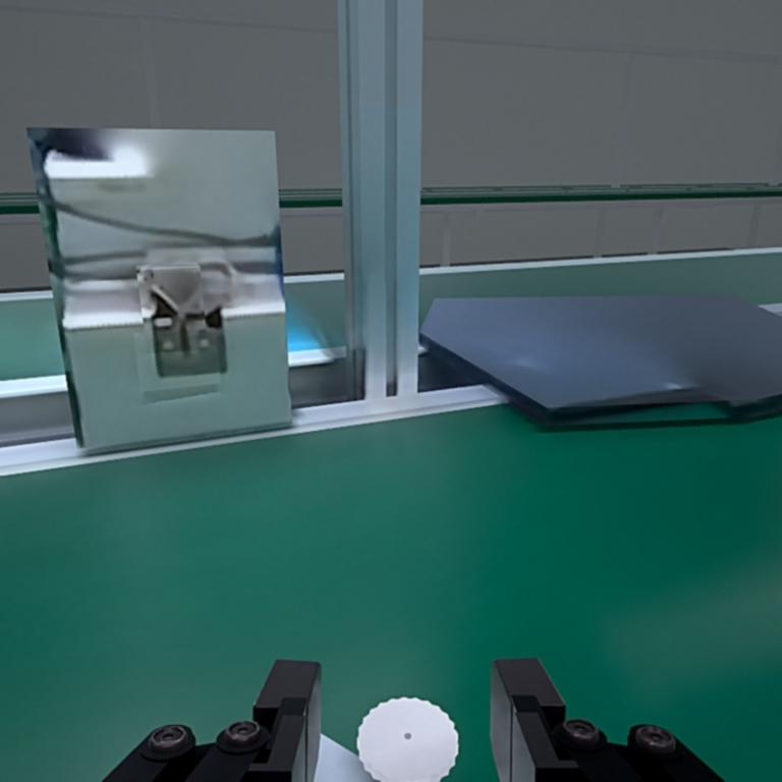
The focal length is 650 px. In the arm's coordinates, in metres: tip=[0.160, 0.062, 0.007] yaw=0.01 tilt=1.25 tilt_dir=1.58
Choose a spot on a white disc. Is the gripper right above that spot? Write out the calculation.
White disc: at (429, 737)
Going straight down, the gripper lands at: (405, 767)
Gap right in the picture ≈ 0.005 m
Gap up in the picture ≈ 0.007 m
Picture right, in the arm's axes = (cos(yaw), sin(yaw)) = (cos(0.01), sin(0.01)) = (1.000, 0.010)
Picture up, in the arm's axes = (-sin(yaw), cos(yaw)) = (-0.010, 1.000)
Move = gap right × picture right + gap up × picture up = 0.005 × (1.000, 0.010) + 0.007 × (-0.010, 1.000) = (0.005, 0.007) m
New position = tip + move = (0.160, 0.062) + (0.005, 0.007) = (0.165, 0.069) m
Length of the move = √(0.005² + 0.007²) = 0.009 m
Lined up (within 0.02 m)? 0.009 < 0.02, so yes
